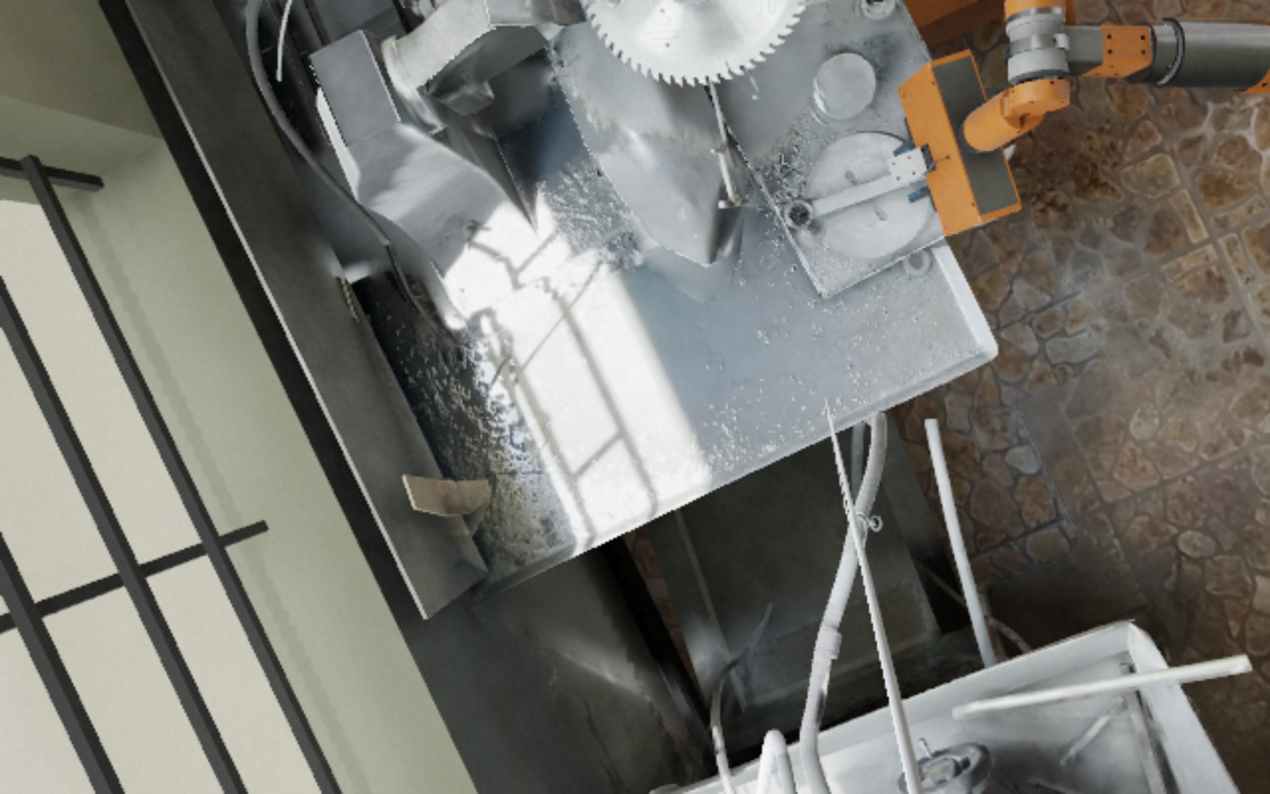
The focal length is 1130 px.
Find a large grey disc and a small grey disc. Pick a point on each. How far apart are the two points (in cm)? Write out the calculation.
Large grey disc: at (884, 225), depth: about 125.7 cm
Small grey disc: at (850, 82), depth: about 122.3 cm
Difference across the image: about 15.5 cm
Depth difference = 125.7 - 122.3 = 3.4 cm
Total distance = sqrt(difference across the image^2 + depth difference^2) = sqrt(15.5^2 + 3.4^2) = 15.9 cm
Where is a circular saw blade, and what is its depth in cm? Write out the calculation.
Pixel: (671, 48)
Edges: (605, 42), (783, 42)
Apparent size = 783 - 605 = 178 px
Actual size: about 16.0 cm
Distance = focal length * actual size / apparent size = 1130 * 16.0 / 178 = 101.6 cm
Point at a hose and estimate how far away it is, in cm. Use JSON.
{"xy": [848, 566], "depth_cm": 101.7}
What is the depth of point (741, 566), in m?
1.865
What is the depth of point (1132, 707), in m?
1.226
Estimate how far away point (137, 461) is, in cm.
225.8
